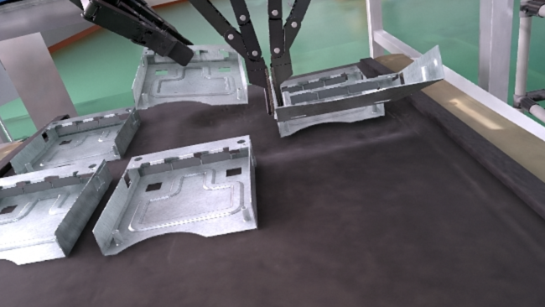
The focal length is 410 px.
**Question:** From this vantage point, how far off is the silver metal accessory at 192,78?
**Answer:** It's roughly 46.9cm from the lens.

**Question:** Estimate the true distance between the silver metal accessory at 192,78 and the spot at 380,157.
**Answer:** 23.9cm or so.

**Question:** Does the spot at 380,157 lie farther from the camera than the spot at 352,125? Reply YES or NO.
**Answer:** NO

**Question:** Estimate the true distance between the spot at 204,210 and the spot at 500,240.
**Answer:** About 20.5cm.

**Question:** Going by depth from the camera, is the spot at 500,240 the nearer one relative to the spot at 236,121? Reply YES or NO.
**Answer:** YES

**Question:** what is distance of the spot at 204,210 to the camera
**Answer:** 31.9cm from the camera.

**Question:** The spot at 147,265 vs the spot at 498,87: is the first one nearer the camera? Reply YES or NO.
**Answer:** YES

